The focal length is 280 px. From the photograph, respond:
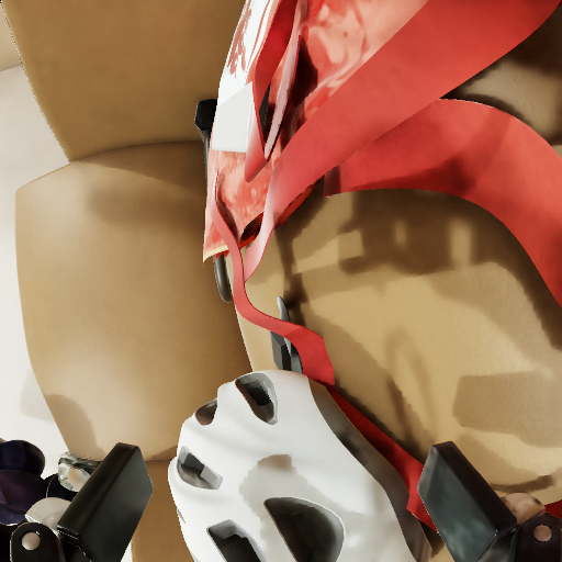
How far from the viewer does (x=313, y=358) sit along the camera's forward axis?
6.83 inches

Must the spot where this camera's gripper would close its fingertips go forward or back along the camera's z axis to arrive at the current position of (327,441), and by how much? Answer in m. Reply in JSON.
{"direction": "forward", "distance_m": 0.022}

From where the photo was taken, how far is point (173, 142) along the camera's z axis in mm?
426

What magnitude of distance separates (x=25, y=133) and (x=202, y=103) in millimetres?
596

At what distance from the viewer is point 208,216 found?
8.86 inches

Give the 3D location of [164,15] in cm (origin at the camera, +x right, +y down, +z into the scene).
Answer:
(-10.8, -24.5, 16.3)

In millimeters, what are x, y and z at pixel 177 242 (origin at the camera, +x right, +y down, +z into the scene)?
(-162, -61, 419)

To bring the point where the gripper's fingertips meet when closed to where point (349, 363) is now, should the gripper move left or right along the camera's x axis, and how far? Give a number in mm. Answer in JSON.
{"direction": "right", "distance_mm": 37}

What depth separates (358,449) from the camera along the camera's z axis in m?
0.098

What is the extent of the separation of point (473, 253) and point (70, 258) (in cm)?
50.3

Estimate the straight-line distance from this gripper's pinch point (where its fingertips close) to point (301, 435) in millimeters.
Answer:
29

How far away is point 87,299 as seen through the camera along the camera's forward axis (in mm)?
377

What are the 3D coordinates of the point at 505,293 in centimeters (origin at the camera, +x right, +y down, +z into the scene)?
(6.4, 0.4, 6.3)

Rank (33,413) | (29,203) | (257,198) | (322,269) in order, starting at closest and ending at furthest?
(257,198) → (322,269) → (29,203) → (33,413)

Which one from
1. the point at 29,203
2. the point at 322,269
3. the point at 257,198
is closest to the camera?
the point at 257,198

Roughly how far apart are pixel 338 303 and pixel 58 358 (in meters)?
0.490

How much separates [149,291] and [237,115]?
1.171ft

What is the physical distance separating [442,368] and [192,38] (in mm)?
342

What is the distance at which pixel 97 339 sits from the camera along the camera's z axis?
1.248 feet

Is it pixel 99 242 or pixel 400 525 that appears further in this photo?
pixel 99 242

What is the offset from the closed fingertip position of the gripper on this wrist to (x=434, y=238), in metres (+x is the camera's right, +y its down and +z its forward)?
(0.048, -0.070, 0.003)

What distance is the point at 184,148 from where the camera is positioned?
0.434 meters

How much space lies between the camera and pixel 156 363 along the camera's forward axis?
0.403 m

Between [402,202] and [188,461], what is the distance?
0.181 meters

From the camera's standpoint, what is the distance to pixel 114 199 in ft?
1.257

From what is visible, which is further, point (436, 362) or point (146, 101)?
point (146, 101)

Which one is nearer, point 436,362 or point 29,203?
point 436,362
